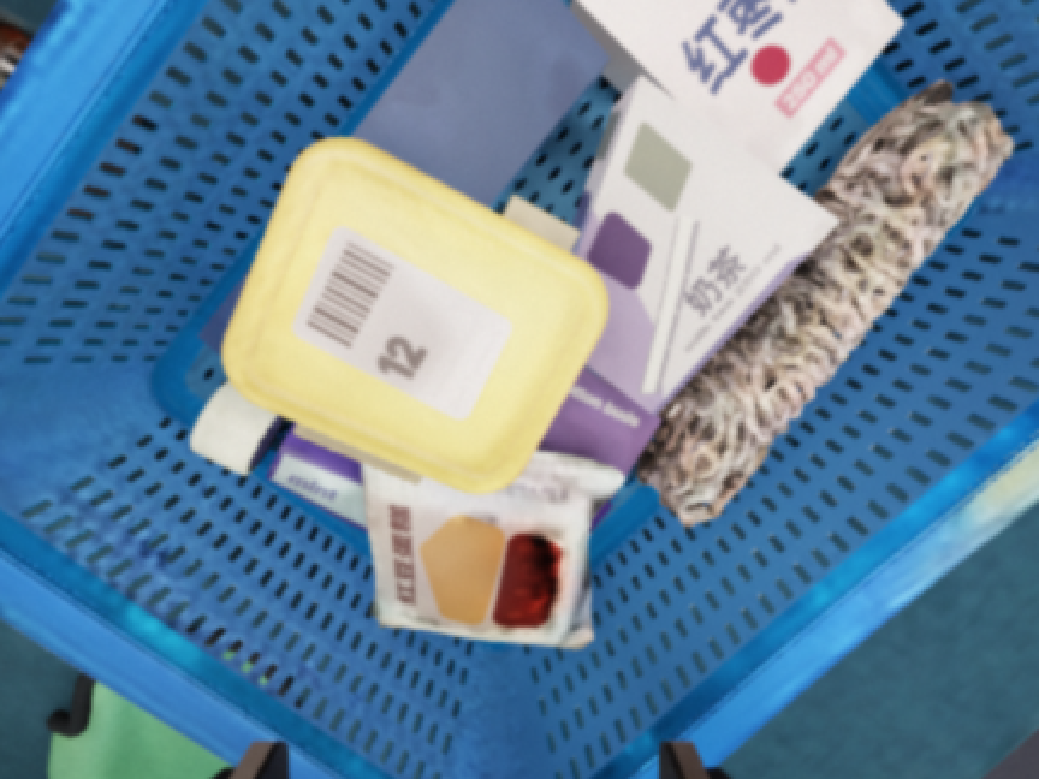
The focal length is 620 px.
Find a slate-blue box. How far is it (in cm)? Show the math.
Position in the image: (513, 97)
Opposite edges: (428, 35), (555, 133)
Apparent size = √((555 - 428)² + (133 - 35)²) = 160 px
True size ≈ 4.9 cm
Depth = focal length · true size / apparent size = 620 · 4.9 / 160 = 19.0 cm
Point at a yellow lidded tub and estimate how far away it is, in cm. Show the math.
Position in the image: (364, 294)
Opposite edges: (255, 256), (574, 383)
Apparent size = √((574 - 255)² + (383 - 256)²) = 343 px
True size ≈ 8.6 cm
Depth = focal length · true size / apparent size = 620 · 8.6 / 343 = 15.5 cm
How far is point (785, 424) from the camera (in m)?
0.221
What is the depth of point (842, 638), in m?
0.190
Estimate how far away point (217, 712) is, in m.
0.195
